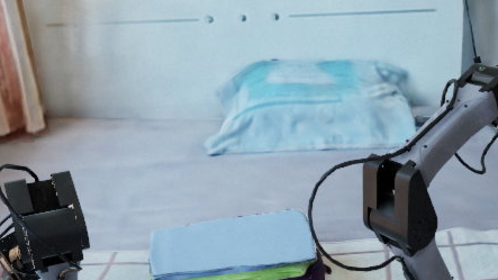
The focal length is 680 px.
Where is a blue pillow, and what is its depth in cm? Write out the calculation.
Location: (313, 89)
Edges: (220, 106), (410, 98)
Size in the image = √((410 − 220)² + (106 − 98)²) = 190 px
Real size ≈ 71.5 cm
Distance = focal length × real size / size in the image = 680 × 71.5 / 190 = 255.9 cm
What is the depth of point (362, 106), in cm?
237.5
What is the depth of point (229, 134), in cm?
235.1
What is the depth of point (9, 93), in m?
2.356
